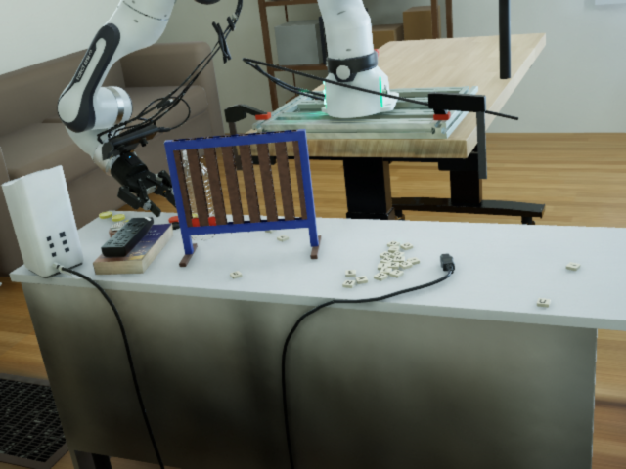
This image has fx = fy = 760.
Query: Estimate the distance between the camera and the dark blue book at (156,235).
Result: 1.60 m
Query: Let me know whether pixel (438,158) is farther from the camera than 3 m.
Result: no
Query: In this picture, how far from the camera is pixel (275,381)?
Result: 1.45 m
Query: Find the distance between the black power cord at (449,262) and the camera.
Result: 1.36 m
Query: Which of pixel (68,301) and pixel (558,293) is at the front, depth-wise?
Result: pixel (558,293)
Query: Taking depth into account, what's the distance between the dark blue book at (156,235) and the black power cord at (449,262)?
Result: 0.63 m
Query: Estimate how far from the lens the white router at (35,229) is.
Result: 1.49 m
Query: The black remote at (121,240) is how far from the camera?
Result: 1.53 m
